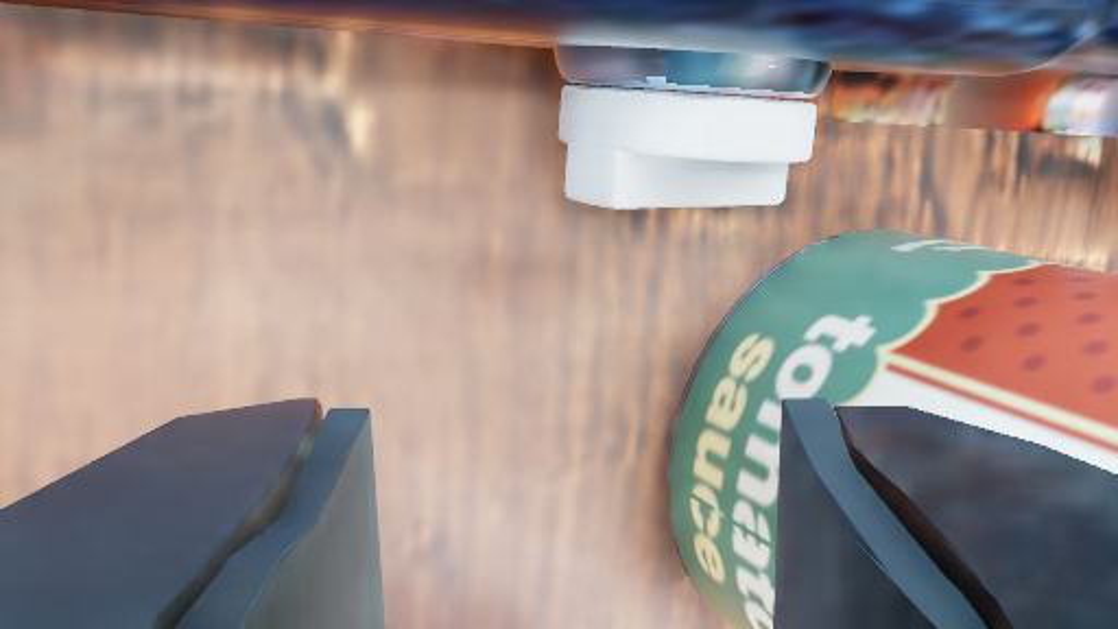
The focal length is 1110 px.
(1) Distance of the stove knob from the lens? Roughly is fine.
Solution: 11 cm
